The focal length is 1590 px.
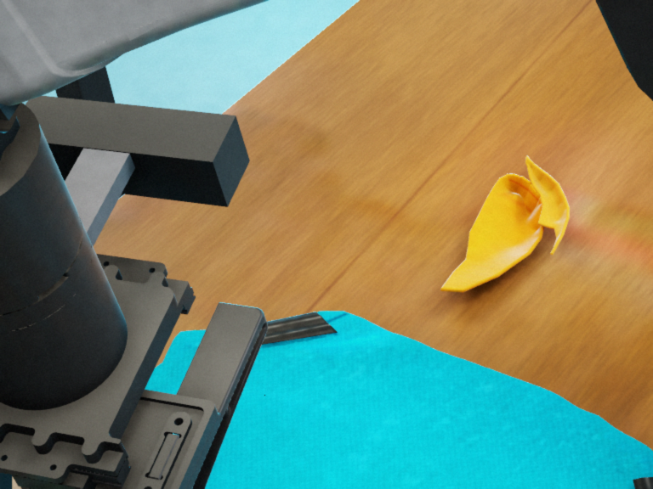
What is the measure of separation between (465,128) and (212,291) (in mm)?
199

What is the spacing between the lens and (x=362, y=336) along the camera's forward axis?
0.85m

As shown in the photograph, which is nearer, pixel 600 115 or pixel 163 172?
pixel 163 172

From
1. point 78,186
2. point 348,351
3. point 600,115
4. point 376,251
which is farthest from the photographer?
point 600,115

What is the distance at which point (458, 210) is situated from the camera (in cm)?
92.8

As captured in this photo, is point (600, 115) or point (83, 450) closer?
point (83, 450)

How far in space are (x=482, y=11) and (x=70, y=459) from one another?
60.7 cm

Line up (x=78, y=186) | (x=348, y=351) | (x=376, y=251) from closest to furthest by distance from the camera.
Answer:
(x=78, y=186)
(x=348, y=351)
(x=376, y=251)

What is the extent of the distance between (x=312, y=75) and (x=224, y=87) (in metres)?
1.36

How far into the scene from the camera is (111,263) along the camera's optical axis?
0.62 meters

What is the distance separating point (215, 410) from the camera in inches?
22.93

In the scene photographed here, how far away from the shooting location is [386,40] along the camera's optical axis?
107.5cm

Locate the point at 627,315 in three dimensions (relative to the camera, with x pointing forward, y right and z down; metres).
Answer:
(0.844, 0.159, 0.038)

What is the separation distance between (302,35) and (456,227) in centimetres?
160.6

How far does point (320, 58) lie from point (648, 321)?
1.092 ft

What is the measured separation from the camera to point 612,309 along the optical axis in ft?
2.78

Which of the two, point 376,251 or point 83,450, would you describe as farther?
point 376,251

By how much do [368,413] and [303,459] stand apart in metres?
0.04

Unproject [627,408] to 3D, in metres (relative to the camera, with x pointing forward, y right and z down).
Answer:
(0.793, 0.149, 0.082)

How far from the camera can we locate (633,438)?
0.77 meters

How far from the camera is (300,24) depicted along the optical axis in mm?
2512

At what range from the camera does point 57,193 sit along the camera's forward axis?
20.69 inches

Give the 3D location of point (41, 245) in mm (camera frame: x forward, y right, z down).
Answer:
(522, -93, 0)
